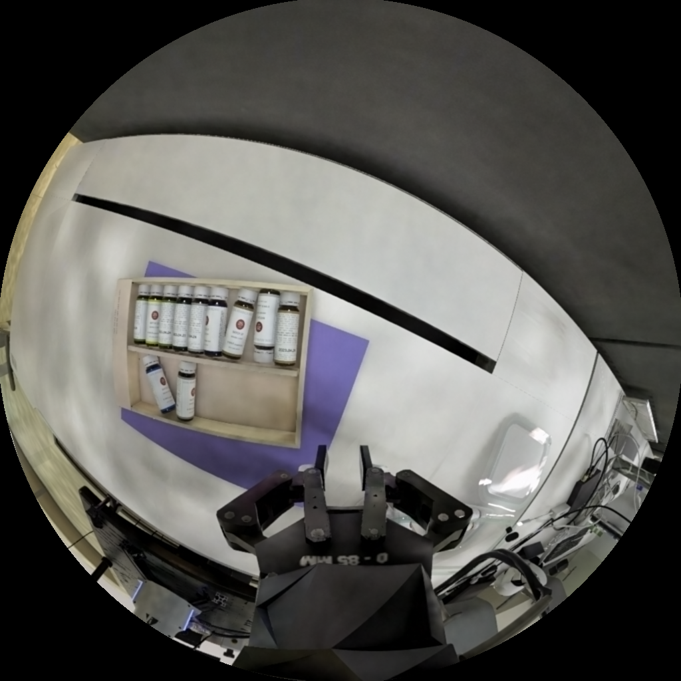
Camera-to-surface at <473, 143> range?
~6.2 inches.
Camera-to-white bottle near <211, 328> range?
~9.2 inches.
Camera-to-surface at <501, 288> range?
~11.1 inches.
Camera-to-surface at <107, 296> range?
~9.6 inches.
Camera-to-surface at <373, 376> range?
~10.9 inches.
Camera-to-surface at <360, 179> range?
~10.2 inches.
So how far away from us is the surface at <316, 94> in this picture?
~6.4 inches.
